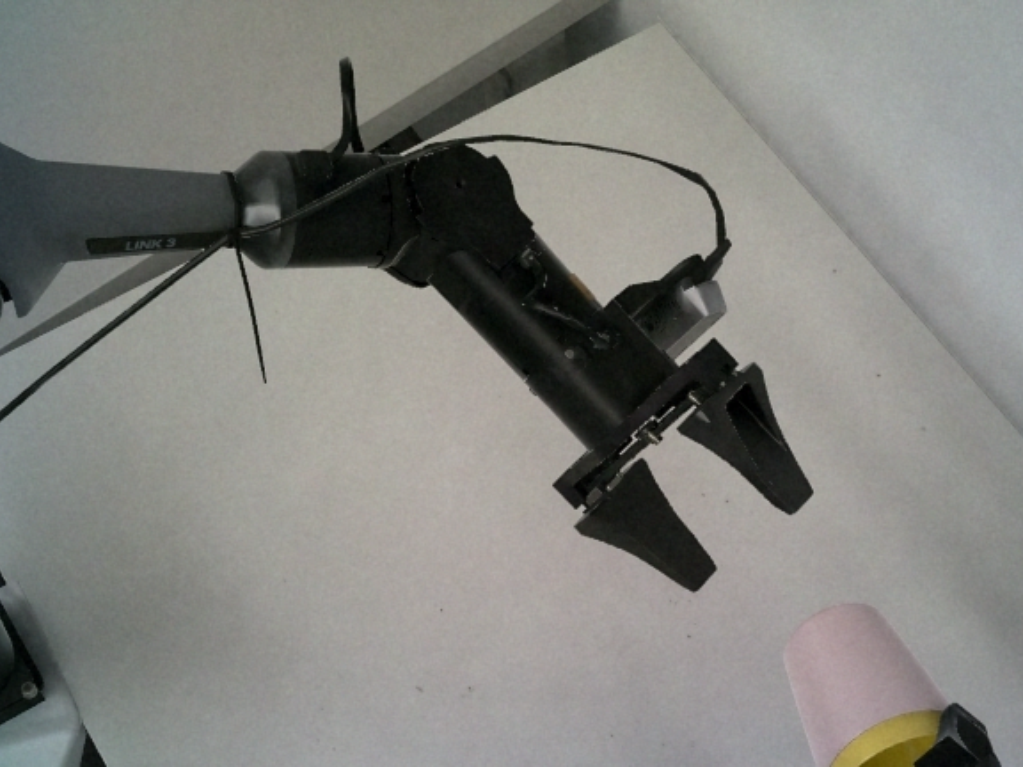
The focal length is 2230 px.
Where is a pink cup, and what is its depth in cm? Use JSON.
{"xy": [858, 680], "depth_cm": 106.6}
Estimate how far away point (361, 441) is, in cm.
143.5
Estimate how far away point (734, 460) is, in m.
1.077
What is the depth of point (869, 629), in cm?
109.3
